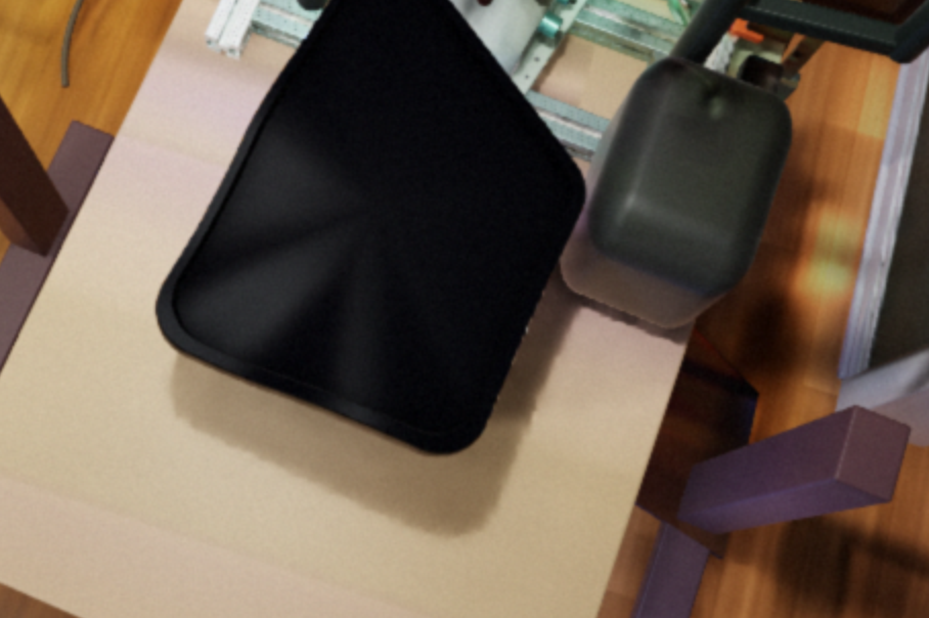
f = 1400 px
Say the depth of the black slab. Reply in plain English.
I'd estimate 1172 mm.
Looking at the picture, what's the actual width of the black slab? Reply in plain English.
I'd say 280 mm.
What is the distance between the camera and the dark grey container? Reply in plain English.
1186 mm, roughly.
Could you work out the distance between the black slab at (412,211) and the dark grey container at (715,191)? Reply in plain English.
roughly 258 mm
